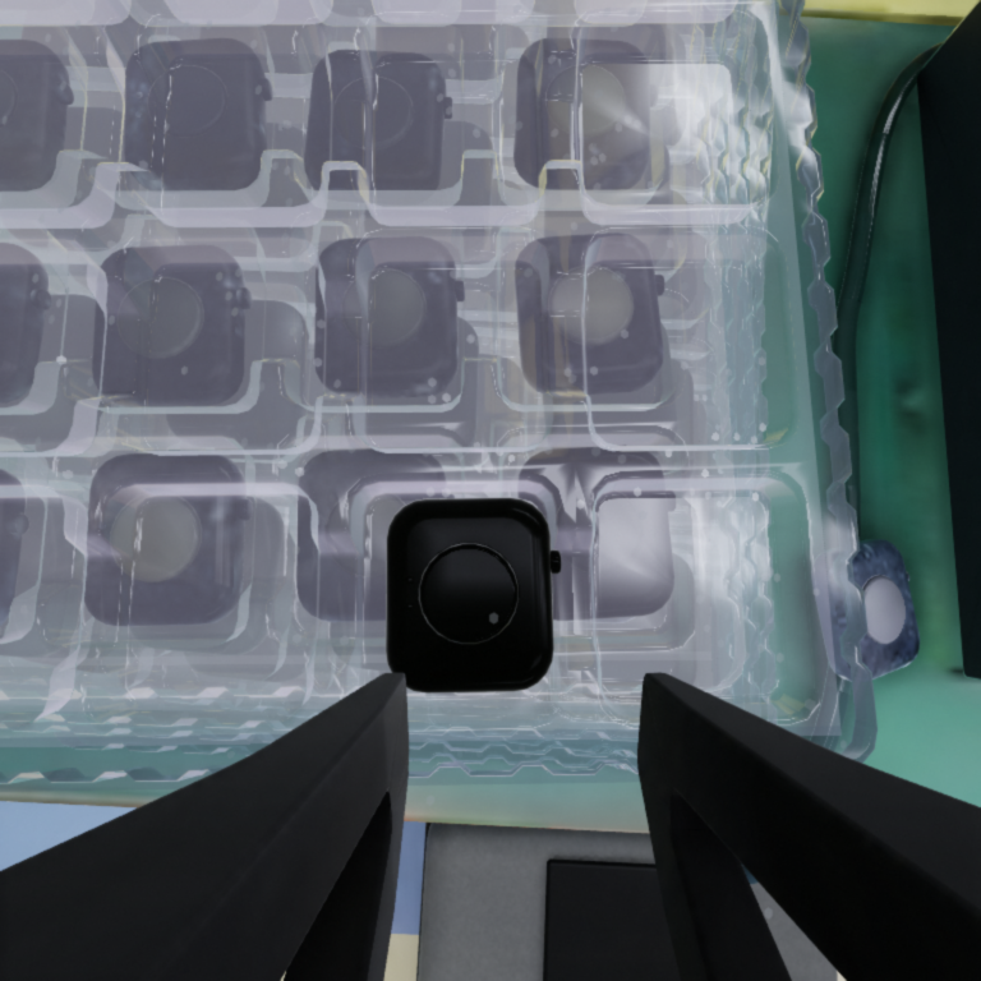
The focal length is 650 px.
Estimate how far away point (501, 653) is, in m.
0.146
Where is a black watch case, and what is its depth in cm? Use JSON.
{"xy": [463, 580], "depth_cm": 14.7}
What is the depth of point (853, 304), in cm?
24.5
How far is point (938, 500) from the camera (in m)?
0.243
